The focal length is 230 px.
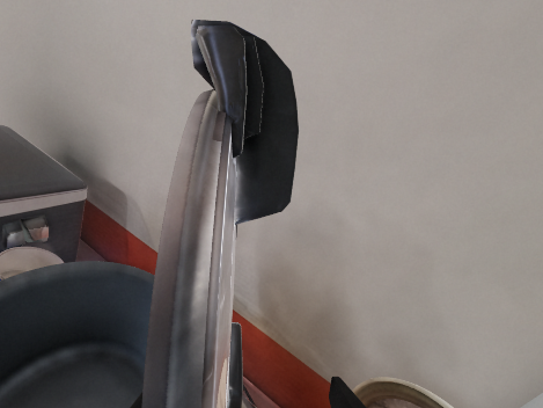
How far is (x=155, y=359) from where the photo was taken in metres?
0.074

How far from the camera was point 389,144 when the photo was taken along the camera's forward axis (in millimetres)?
461

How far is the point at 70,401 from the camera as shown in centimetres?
40.2

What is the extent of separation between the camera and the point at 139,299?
46.5 centimetres

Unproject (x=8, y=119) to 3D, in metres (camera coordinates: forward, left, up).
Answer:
(0.867, 1.184, 0.375)

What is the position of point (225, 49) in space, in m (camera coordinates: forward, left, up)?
(0.125, 0.028, 0.084)

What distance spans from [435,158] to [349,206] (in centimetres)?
15.9

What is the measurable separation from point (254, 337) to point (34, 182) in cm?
70.1

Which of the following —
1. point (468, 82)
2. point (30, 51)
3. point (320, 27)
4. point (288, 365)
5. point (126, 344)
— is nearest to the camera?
point (468, 82)

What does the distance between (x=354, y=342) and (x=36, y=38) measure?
1377 millimetres

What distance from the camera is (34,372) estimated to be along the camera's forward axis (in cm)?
40.7

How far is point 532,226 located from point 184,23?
0.776 metres

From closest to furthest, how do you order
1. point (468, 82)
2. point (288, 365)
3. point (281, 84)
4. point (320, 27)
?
1. point (281, 84)
2. point (468, 82)
3. point (320, 27)
4. point (288, 365)

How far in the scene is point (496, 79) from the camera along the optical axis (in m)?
0.405

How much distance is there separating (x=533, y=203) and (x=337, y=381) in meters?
0.489

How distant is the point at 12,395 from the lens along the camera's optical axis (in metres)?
0.367

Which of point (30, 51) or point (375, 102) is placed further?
point (30, 51)

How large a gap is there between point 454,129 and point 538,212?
0.173 meters

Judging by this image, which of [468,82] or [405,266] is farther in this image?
[405,266]

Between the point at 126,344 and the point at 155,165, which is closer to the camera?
the point at 126,344

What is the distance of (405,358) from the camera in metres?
0.528

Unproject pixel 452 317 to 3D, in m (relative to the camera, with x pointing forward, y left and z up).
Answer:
(0.486, -0.322, -0.210)

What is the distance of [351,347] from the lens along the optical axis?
0.560m
